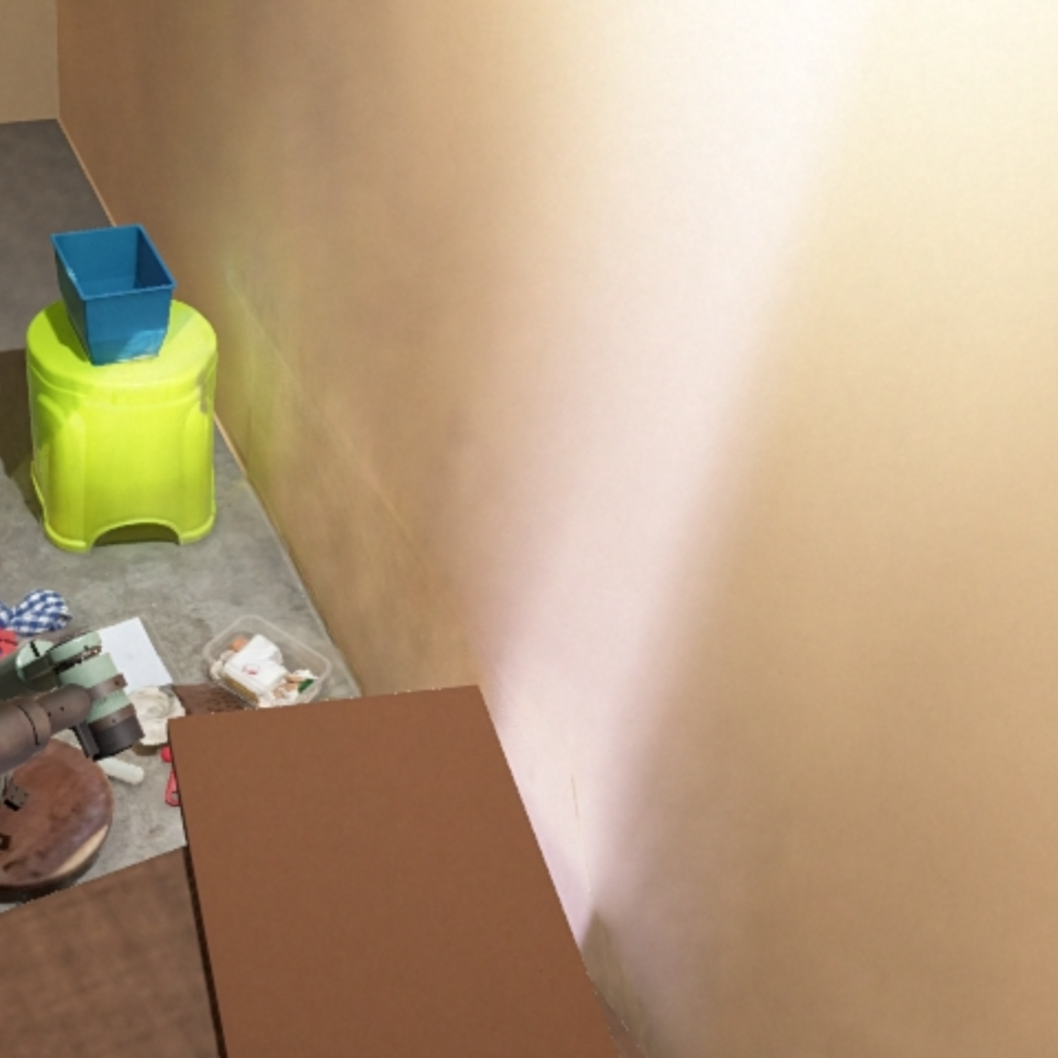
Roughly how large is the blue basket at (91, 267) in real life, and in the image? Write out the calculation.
Real span ≈ 24.0 cm
Edge pixels: (106, 227), (131, 361)
Span in pixels = √((131 − 106)² + (361 − 227)²) = 136 px
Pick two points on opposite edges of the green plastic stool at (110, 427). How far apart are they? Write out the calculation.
Real span ≈ 31.8 cm
Edge pixels: (31, 427), (213, 427)
Span in pixels = 213 − 31 = 182 px
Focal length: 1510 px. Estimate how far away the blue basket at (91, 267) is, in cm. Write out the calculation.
Distance from the camera = focal length × real span ÷ span in pixels = 1510 × 24.0 ÷ 136 = 266.5 cm
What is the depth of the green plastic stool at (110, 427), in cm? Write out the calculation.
Distance from the camera = focal length × real span ÷ span in pixels = 1510 × 31.8 ÷ 182 = 263.8 cm
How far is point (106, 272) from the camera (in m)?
2.661
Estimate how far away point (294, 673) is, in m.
2.568
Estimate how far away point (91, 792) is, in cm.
229.7
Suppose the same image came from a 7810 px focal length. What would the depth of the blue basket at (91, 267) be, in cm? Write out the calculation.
Distance from the camera = focal length × real span ÷ span in pixels = 7810 × 24.0 ÷ 136 = 1378.2 cm
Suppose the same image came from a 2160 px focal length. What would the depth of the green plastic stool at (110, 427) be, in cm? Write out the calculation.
Distance from the camera = focal length × real span ÷ span in pixels = 2160 × 31.8 ÷ 182 = 377.4 cm
